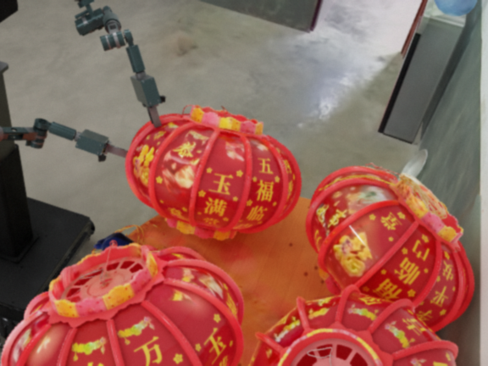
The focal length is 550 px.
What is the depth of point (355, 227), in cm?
159.5
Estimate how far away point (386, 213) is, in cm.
161.4
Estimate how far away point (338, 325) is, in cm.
135.9
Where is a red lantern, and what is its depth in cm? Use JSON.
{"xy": [219, 199], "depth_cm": 167.9}
